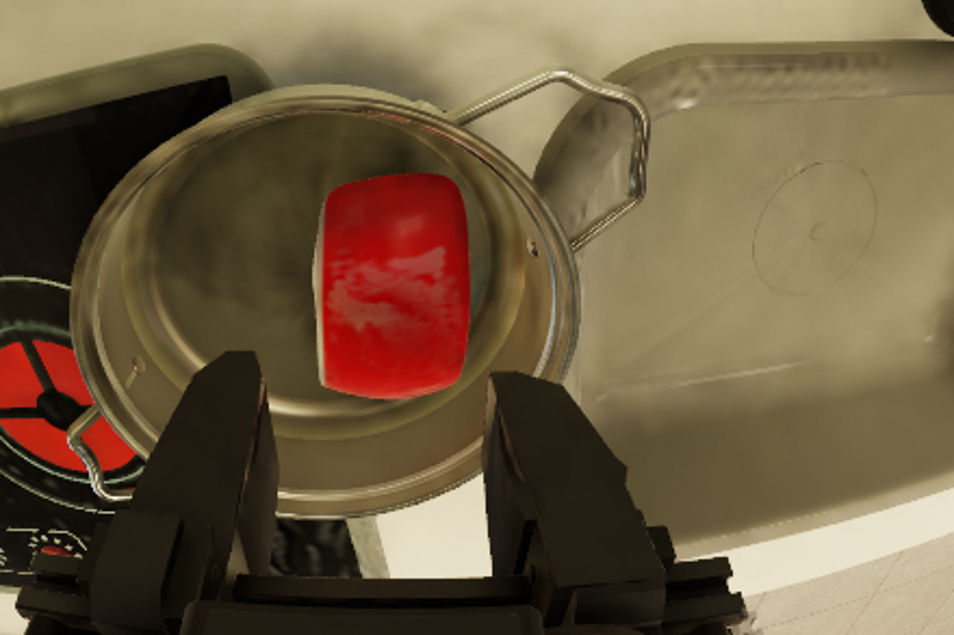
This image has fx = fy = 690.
The estimated width of the toy food is 2.8 cm.
